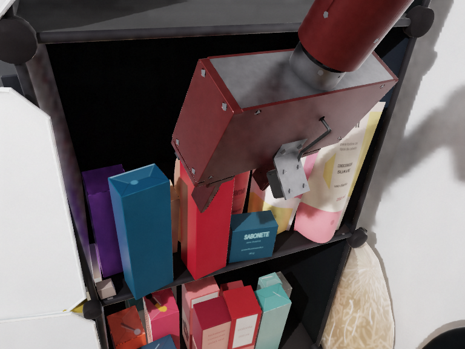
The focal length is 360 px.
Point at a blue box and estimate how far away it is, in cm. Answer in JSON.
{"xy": [144, 258], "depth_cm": 44.2}
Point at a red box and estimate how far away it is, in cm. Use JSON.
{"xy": [249, 315], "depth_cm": 61.7}
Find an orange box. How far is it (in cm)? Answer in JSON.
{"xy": [125, 333], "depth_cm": 60.1}
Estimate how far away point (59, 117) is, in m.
0.503
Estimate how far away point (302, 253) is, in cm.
78.3
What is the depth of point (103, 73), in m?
0.584
